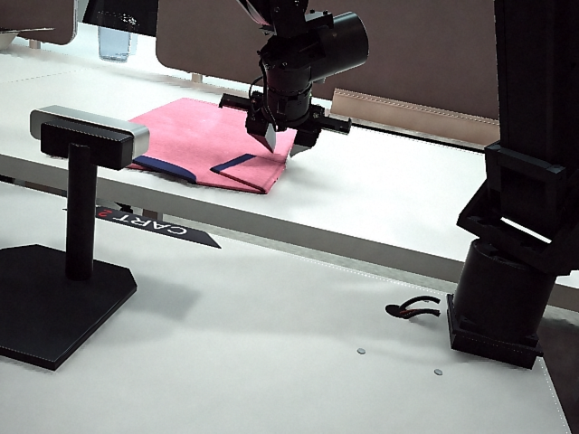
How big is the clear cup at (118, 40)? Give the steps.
Real size ≈ 12.5 cm
Endpoints: (118, 13), (118, 63)
Size in pixels = 63 − 13 = 50 px
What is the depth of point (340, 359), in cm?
36.0
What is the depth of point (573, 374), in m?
1.805
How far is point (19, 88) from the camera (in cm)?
91.2
